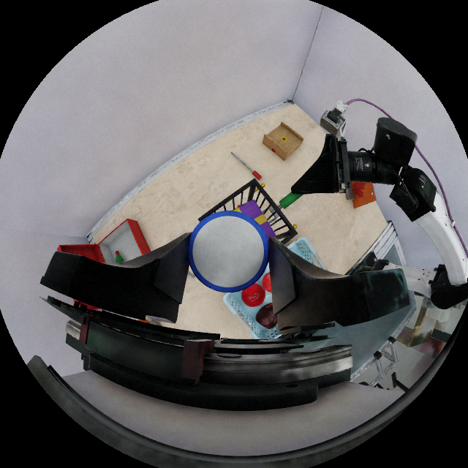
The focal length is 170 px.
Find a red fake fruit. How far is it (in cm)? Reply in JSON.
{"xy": [252, 299], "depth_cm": 45.3}
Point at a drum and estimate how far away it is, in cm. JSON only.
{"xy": [227, 259], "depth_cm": 13.4}
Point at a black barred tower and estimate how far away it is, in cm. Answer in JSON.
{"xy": [255, 184], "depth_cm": 22.4}
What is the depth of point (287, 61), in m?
0.361
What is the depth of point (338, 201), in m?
0.547
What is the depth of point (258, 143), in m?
0.573
